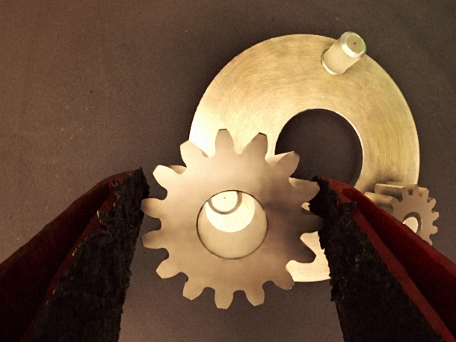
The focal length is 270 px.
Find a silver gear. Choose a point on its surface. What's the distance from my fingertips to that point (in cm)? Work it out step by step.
Where the fingertips would meet: pixel (231, 197), depth ≈ 7.2 cm
Silver gear: pixel (218, 249), depth ≈ 6.1 cm
Forward = object depth − fingertip depth = 6.1 − 7.2 = -1.1 cm
Right of the fingertips ≈ -0.3 cm
Down from the fingertips ≈ 1.1 cm
Distance = √(forward² + right² + down²) = √((-1.1)² + (-0.3)² + 1.1²) = 1.6 cm
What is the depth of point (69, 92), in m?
0.139
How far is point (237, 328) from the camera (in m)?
0.138
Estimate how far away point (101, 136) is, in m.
0.139
